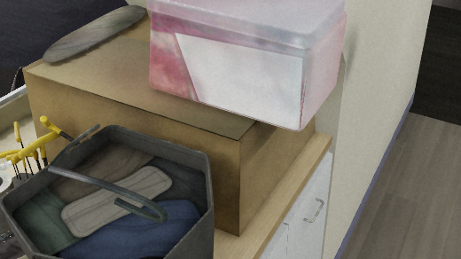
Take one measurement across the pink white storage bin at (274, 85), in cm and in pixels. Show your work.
Physical size ≈ 48.5 cm
Opposite edges: (150, 72), (338, 71)
Size in pixels = √((338 - 150)² + (72 - 71)²) = 188 px
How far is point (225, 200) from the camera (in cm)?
139.1
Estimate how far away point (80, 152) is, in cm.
125.1
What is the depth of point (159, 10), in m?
1.277
